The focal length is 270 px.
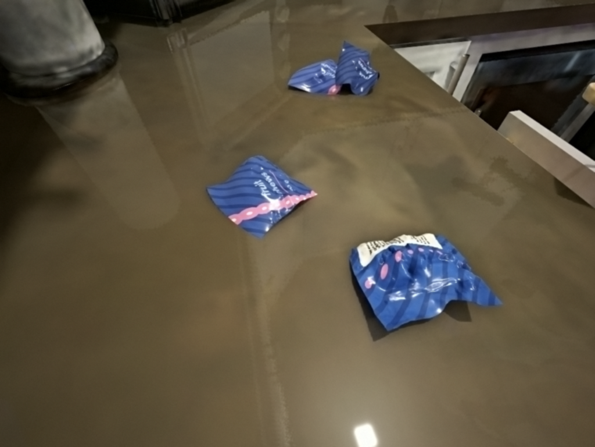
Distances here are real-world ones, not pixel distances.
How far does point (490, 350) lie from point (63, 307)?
261 millimetres

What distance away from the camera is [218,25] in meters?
0.53

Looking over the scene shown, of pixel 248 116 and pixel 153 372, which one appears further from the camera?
pixel 248 116

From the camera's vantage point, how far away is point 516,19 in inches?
22.98

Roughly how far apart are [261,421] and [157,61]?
19.40 inches

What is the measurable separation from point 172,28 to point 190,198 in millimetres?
475

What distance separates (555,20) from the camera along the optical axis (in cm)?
60.6

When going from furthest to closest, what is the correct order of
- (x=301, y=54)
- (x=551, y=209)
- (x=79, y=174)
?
(x=301, y=54) → (x=79, y=174) → (x=551, y=209)

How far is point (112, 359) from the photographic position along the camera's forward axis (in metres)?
0.15

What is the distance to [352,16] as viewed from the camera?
1.831 feet

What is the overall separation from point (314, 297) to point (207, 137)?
0.689ft

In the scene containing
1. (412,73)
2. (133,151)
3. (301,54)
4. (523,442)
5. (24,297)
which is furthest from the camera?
(301,54)

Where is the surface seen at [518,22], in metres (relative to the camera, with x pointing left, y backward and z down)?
(-0.478, -0.590, -0.434)

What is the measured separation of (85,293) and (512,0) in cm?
94.6

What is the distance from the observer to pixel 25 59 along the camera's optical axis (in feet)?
1.13

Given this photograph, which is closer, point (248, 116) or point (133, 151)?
point (133, 151)

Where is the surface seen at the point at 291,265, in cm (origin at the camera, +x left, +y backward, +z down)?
(0.4, -19.2, 2.9)

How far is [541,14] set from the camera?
0.59m

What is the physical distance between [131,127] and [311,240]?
0.824ft

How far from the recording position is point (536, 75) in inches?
29.39

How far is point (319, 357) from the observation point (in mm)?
154

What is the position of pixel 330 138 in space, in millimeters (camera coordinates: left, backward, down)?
(-35, -287, -89)

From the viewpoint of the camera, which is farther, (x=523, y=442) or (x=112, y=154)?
(x=112, y=154)
